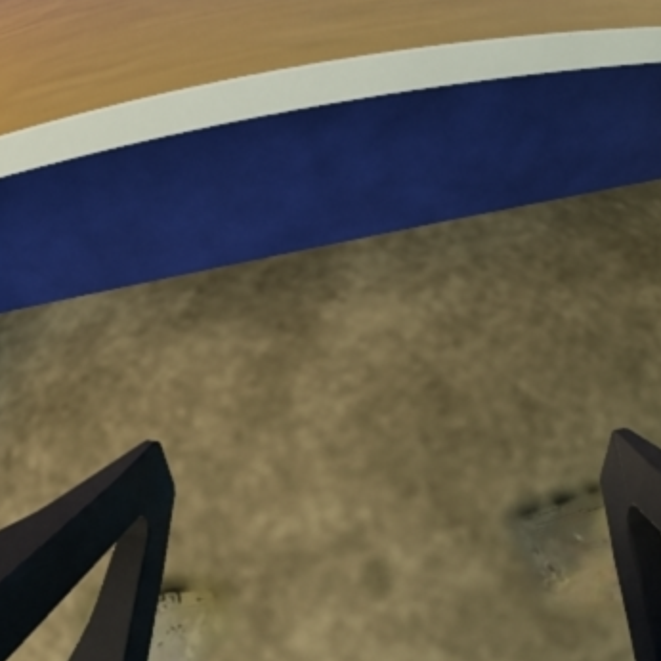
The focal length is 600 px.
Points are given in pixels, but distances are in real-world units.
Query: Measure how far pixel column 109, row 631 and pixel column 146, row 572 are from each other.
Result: 13 millimeters
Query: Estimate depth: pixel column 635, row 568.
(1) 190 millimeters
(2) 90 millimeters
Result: 2
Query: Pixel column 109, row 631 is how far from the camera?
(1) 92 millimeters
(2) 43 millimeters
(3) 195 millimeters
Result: 1
